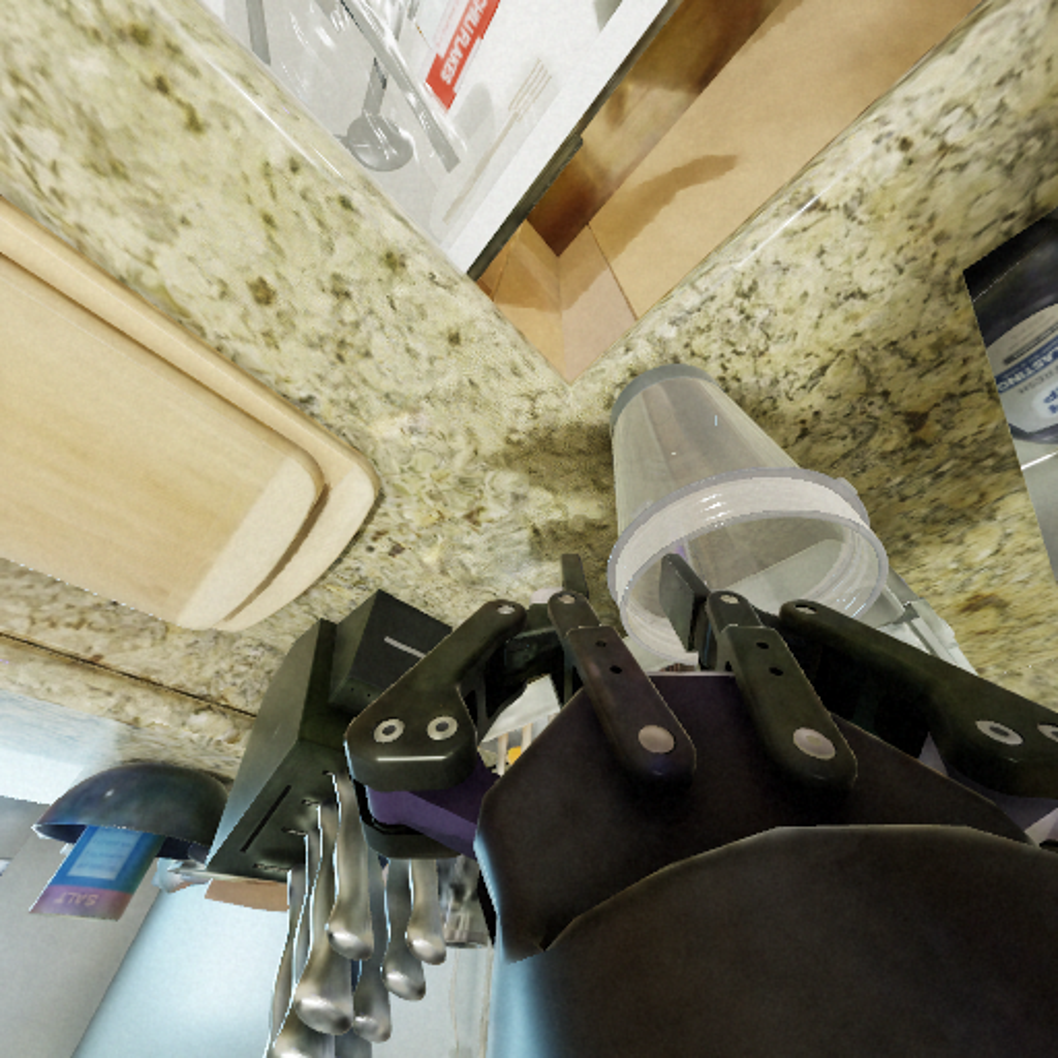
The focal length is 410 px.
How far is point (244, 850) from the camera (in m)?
0.29
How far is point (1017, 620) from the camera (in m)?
0.42
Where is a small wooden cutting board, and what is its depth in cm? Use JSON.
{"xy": [193, 494], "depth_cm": 30.2}
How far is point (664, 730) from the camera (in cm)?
6.9
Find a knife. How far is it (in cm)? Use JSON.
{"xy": [432, 941], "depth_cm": 23.8}
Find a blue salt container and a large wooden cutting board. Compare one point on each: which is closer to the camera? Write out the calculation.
Blue salt container: pixel (112, 875), depth ~ 40.2 cm
Large wooden cutting board: pixel (50, 257), depth ~ 21.7 cm
Compare the depths: 21.7 < 40.2
Closer: large wooden cutting board
